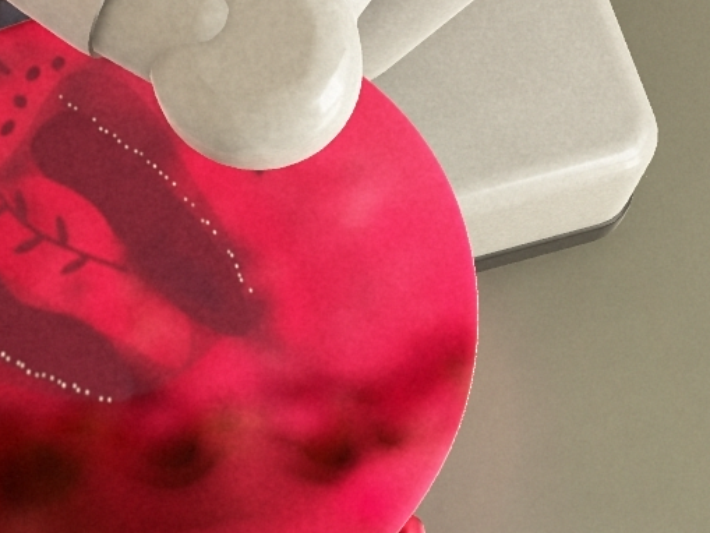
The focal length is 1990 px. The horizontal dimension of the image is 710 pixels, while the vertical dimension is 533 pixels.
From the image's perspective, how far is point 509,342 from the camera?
2.415m

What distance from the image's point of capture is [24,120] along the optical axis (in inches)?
62.08

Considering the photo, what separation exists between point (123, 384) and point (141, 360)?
0.022 meters

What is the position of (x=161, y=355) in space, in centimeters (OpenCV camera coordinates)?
(-14.4, 6.6, 152.2)

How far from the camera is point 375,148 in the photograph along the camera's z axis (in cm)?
159.6

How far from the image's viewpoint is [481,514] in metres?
2.339

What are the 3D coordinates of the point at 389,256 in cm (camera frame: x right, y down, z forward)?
(2.7, -0.8, 156.5)

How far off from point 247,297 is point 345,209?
106 millimetres

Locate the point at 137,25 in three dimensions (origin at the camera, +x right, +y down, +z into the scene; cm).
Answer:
(-12.7, -14.1, 118.2)

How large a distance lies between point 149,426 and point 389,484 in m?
0.182

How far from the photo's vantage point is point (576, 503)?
2353 mm

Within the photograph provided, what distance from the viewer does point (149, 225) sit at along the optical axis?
1.556 meters

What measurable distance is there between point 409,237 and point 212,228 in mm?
153

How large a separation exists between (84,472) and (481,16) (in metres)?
0.936

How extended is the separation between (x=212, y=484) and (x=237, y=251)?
18.4cm

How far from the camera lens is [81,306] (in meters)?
1.529

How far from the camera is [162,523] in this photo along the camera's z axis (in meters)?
1.478

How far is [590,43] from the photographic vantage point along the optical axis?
2245 millimetres
